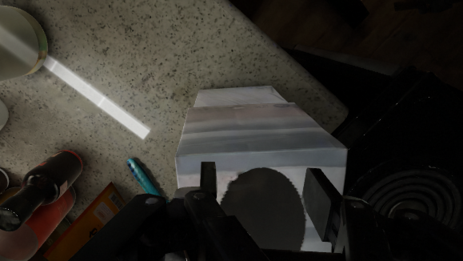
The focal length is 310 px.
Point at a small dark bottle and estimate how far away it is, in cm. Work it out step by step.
Position in the image: (38, 191)
Opposite edges: (36, 165), (63, 193)
Apparent span = √((63 − 36)² + (193 − 165)²) = 39 px
Actual span ≈ 5.2 cm
Depth = focal length × actual span ÷ apparent span = 310 × 5.2 ÷ 39 = 41.3 cm
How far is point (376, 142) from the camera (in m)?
0.412
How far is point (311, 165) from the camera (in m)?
0.198
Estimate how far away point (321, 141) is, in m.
0.206
